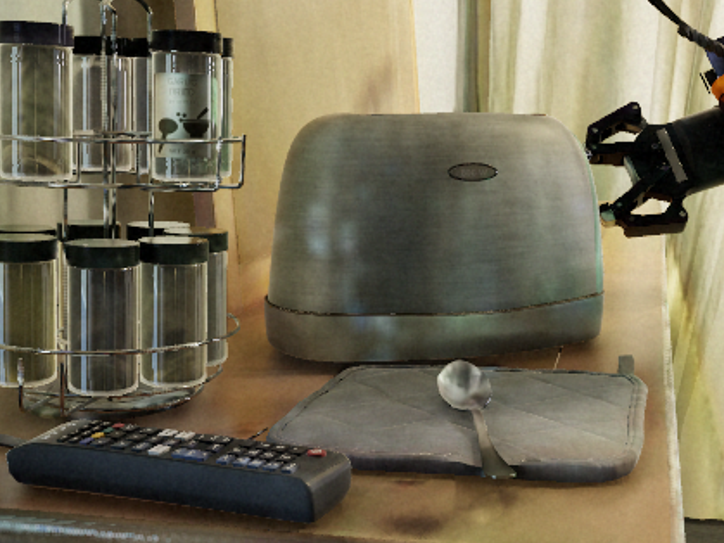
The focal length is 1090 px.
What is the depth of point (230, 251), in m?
1.022
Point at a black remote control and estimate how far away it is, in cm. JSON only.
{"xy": [251, 462], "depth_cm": 52.4}
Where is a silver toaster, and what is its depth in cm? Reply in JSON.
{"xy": [346, 248], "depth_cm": 80.2}
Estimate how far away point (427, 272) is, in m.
0.809
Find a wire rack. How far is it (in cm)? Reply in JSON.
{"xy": [161, 400], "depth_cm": 71.2}
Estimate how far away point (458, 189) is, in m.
0.811
